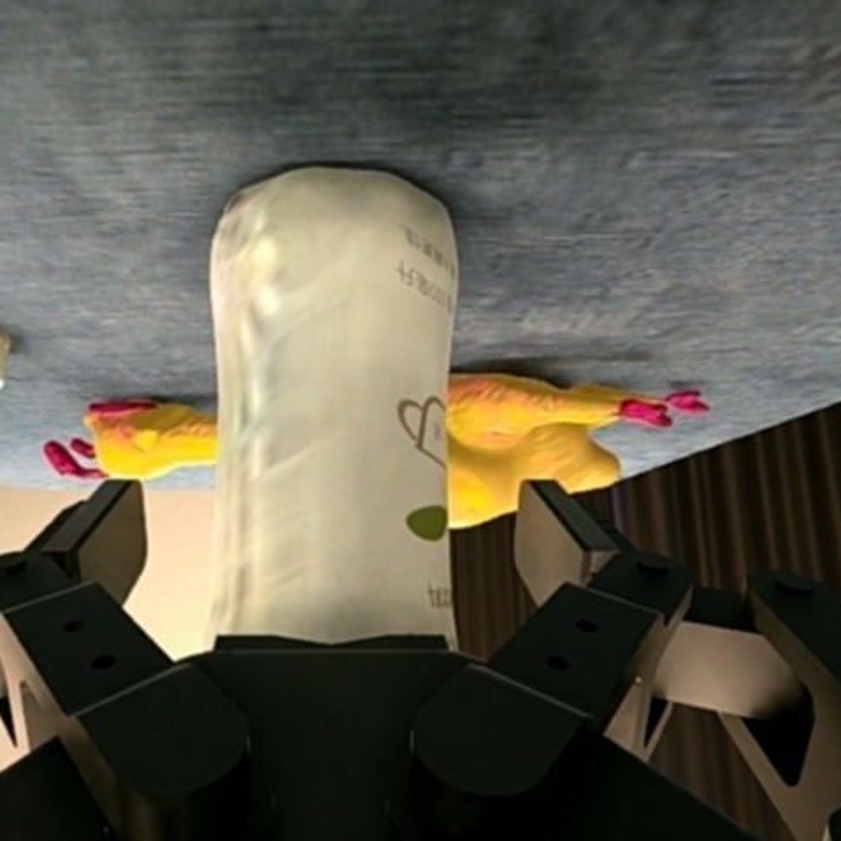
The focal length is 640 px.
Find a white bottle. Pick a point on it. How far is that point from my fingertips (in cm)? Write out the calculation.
Where the fingertips would meet: at (331, 507), depth ≈ 15.2 cm
White bottle: at (346, 473), depth ≈ 13.1 cm
Ahead = object depth − fingertip depth = 13.1 − 15.2 = -2.1 cm
Right of the fingertips ≈ 0.3 cm
Down from the fingertips ≈ -1.0 cm
Distance = √(ahead² + right² + down²) = √((-2.1)² + 0.3² + (-1.0)²) = 2.3 cm
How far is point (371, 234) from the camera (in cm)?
14.1
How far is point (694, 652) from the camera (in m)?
0.10
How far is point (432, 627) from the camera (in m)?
0.13
